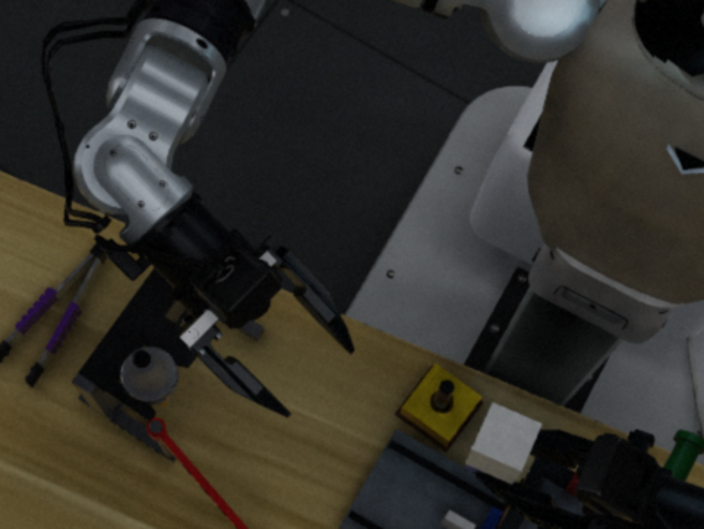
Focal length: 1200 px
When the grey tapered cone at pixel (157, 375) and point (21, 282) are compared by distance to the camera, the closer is the grey tapered cone at pixel (157, 375).
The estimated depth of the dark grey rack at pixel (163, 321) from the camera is 93.7 cm.
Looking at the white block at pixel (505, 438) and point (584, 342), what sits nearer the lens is the white block at pixel (505, 438).
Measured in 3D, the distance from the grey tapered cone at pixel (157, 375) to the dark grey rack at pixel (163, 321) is 5.7 cm.
